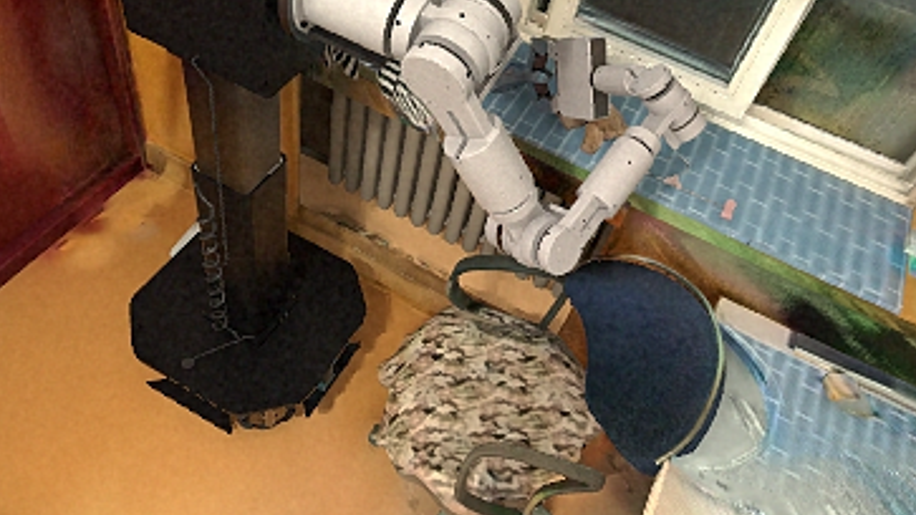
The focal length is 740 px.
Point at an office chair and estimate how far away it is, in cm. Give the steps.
Position in the image: (490, 379)
Endpoints: (384, 410), (723, 365)
Span in the image = sqrt((723 - 384)^2 + (410 - 365)^2) = 342 px
Real span: about 73.9 cm
Distance from the camera = focal length * real span / span in the image = 740 * 73.9 / 342 = 159.9 cm
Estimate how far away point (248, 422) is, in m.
1.887
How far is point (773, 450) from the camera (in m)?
1.423
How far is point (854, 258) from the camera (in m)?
1.539
